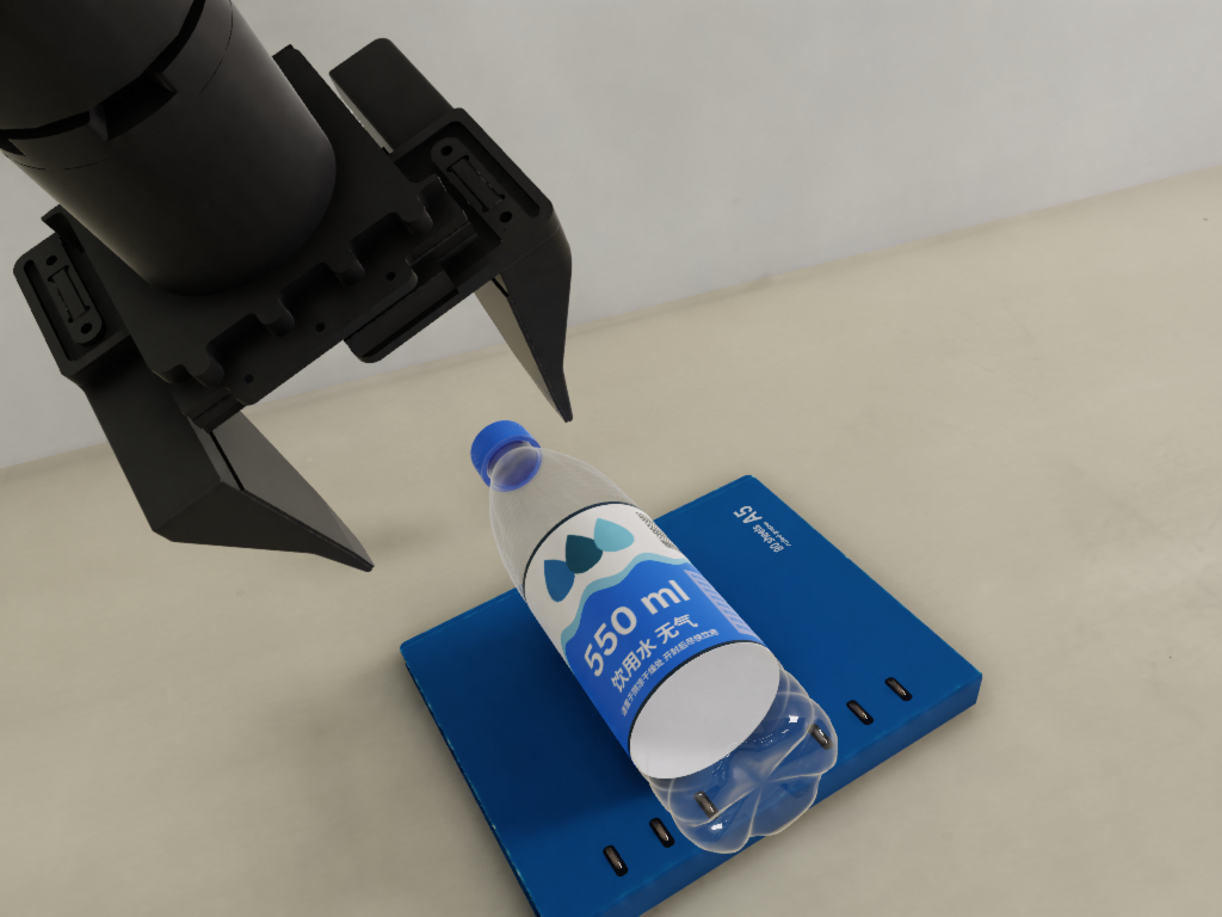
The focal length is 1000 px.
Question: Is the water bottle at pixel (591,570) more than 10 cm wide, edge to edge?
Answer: No.

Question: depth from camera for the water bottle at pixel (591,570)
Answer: 37.3 cm.

